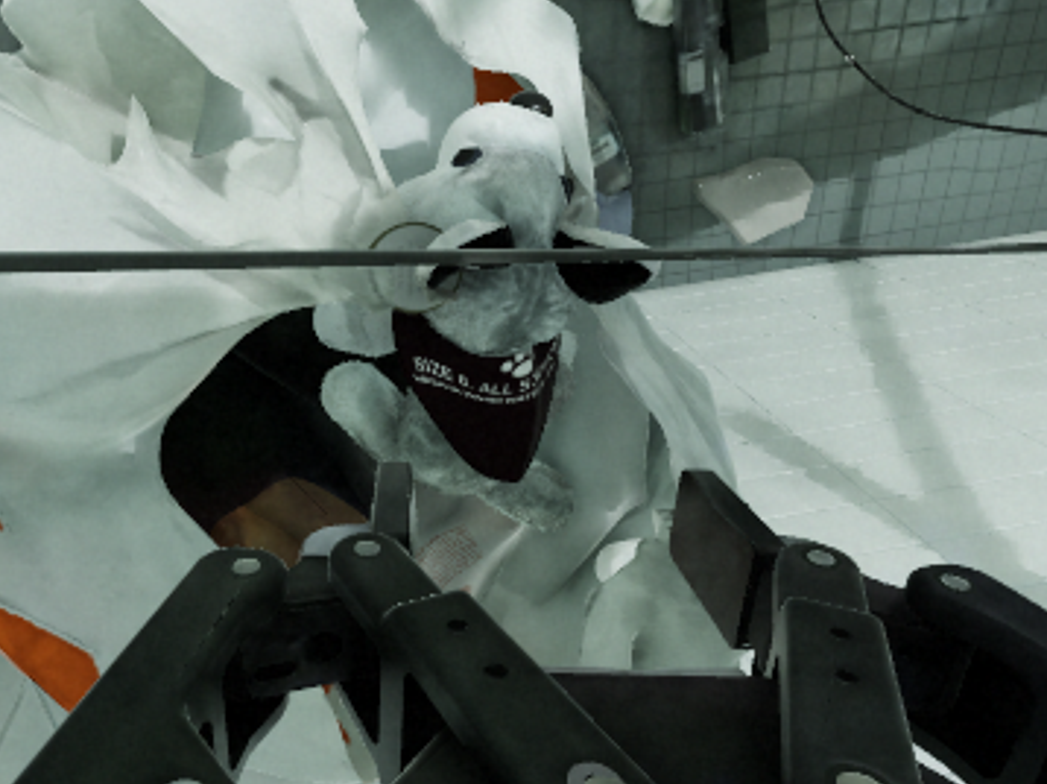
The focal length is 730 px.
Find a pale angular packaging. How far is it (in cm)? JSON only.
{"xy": [753, 203], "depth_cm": 133.5}
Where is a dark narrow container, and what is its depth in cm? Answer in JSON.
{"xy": [709, 106], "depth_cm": 121.9}
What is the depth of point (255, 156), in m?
0.20
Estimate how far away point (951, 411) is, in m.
0.90
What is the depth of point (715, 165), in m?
1.31
